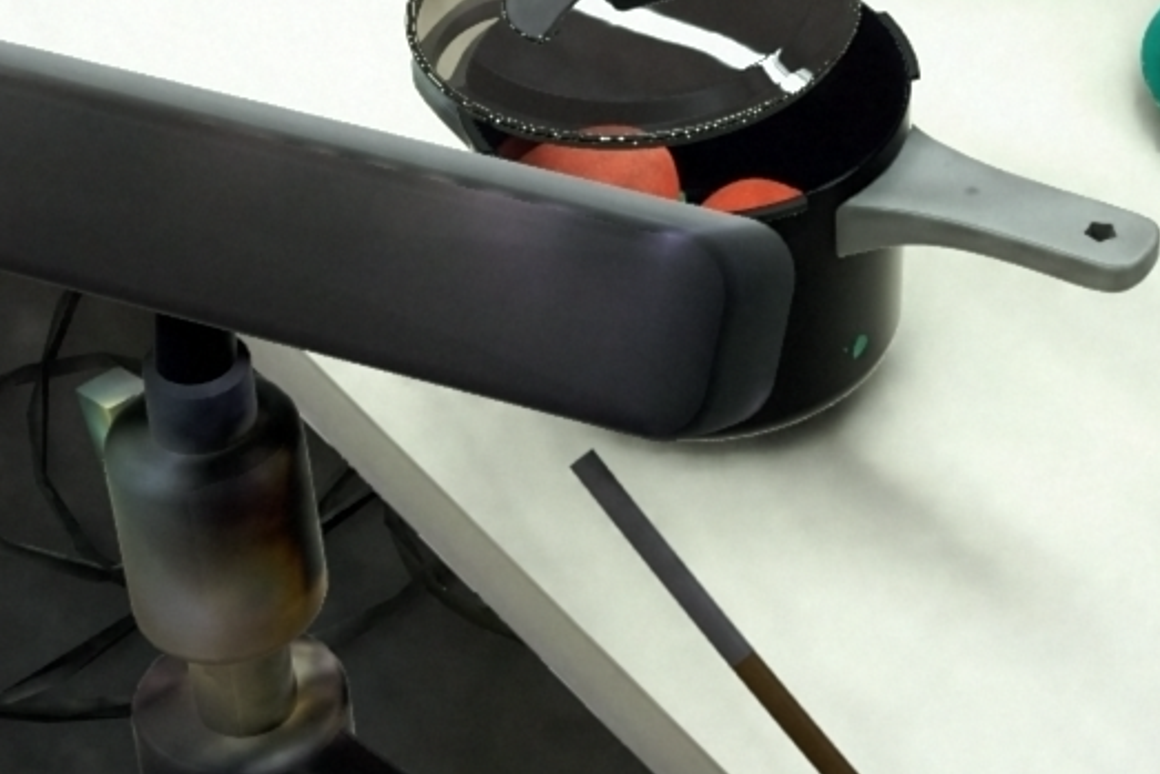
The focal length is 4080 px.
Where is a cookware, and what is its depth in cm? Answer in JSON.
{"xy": [548, 34], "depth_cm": 98.6}
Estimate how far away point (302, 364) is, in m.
1.084
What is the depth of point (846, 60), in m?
1.076
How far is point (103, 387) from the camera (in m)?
0.623
